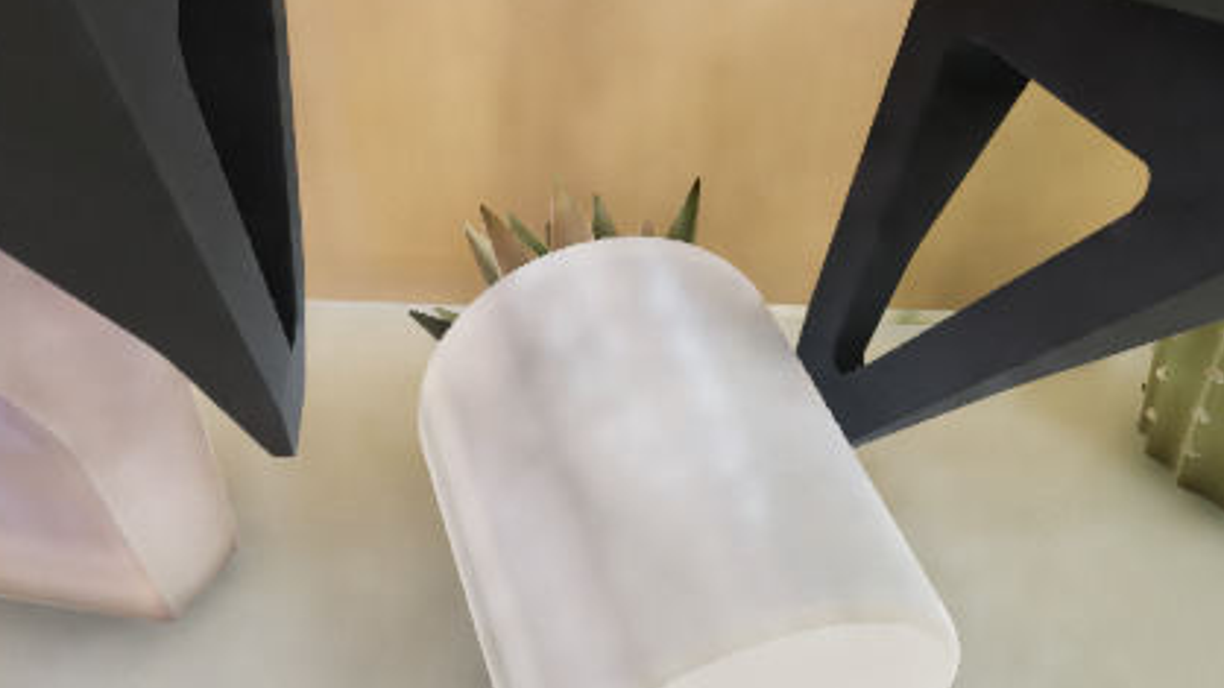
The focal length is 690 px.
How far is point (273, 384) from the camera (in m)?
0.071
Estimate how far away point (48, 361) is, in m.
0.082
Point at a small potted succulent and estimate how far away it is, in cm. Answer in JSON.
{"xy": [721, 537], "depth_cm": 6.3}
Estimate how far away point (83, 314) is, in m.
0.087
